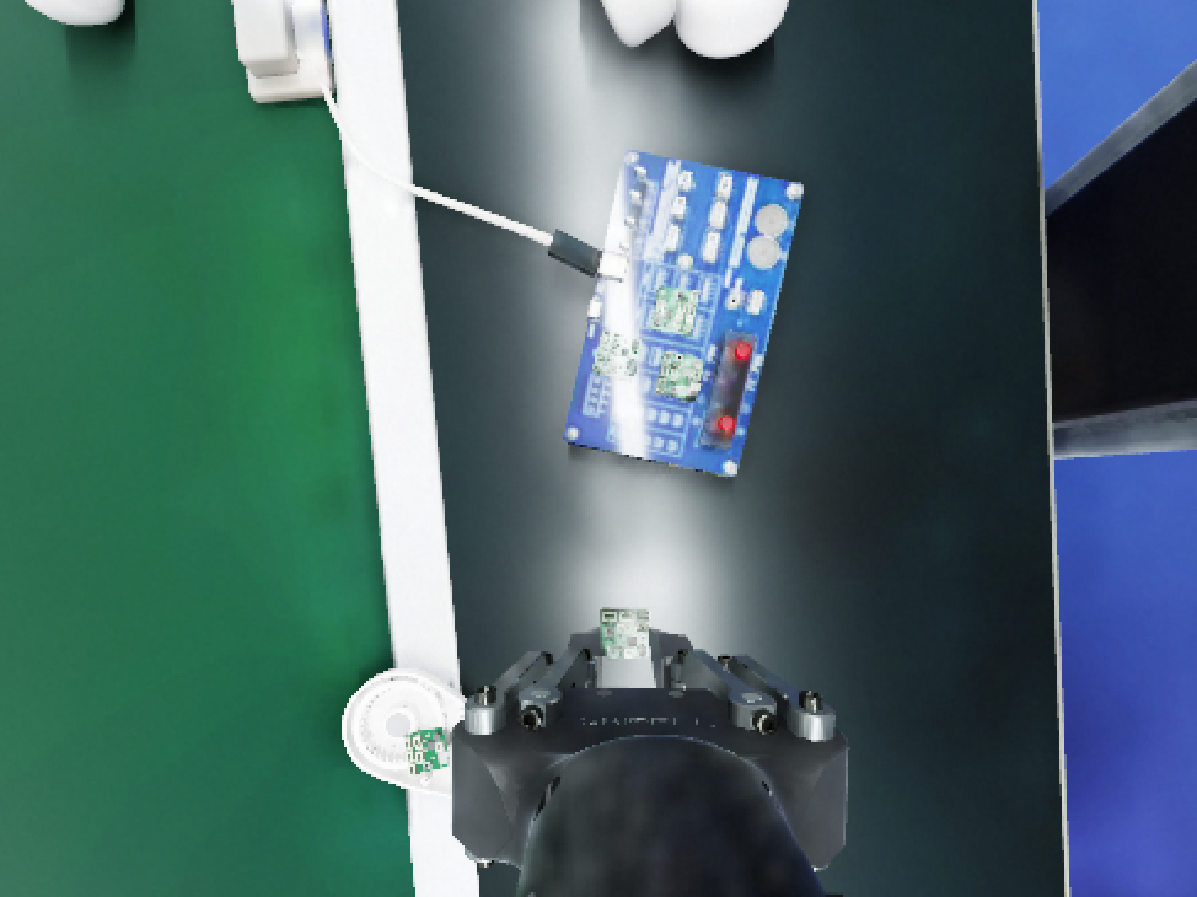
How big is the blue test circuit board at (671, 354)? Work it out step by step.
True size: about 16.6 cm
Edge pixels: (648, 459), (714, 167)
Size in pixels = sqrt((714 - 648)^2 + (459 - 167)^2) = 299 px
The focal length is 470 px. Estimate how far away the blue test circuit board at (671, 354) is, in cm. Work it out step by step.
Depth = focal length * true size / size in pixels = 470 * 16.6 / 299 = 26.1 cm
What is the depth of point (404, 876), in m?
0.31
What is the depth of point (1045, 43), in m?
0.97
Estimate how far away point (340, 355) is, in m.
0.29
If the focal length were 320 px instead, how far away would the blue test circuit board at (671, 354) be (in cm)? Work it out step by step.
Depth = focal length * true size / size in pixels = 320 * 16.6 / 299 = 17.8 cm
